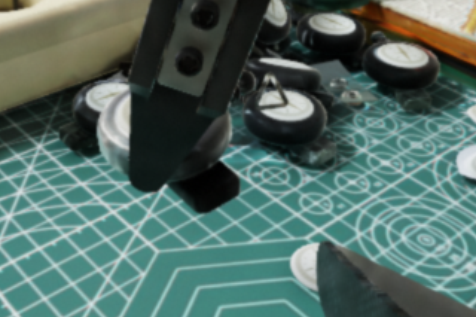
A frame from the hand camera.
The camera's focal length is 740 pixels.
(1) Grasp planning: width of the black round dial near (406,79) (cm)? Roughly is fine. Reply in plain English.
Solution: 3cm wide.
